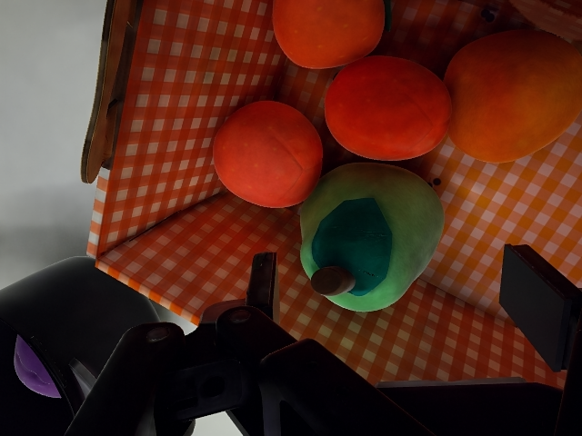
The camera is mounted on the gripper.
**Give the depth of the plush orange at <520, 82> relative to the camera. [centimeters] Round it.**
18 cm

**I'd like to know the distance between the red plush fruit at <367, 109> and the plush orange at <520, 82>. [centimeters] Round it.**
5 cm

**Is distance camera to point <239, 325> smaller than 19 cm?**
Yes

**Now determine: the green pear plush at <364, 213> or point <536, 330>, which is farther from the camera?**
The green pear plush at <364, 213>

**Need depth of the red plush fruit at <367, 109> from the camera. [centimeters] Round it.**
20 cm

